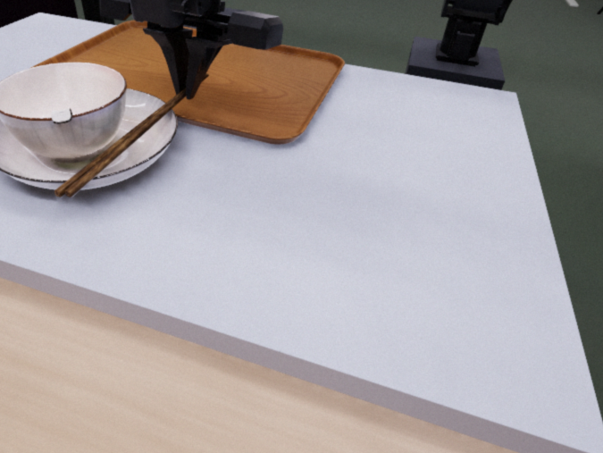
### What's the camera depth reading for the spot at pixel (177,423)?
Approximately 28.1 centimetres.

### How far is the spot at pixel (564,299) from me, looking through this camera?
I'd estimate 35.7 centimetres.

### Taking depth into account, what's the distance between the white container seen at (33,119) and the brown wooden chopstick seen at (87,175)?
~6.5 centimetres

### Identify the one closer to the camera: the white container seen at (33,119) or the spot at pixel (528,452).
Going with the spot at pixel (528,452).

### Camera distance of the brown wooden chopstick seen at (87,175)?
Its depth is about 34.7 centimetres.

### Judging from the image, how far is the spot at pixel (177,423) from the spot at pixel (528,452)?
21.4 centimetres or so.

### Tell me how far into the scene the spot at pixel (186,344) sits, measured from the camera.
Estimated at 32.0 centimetres.

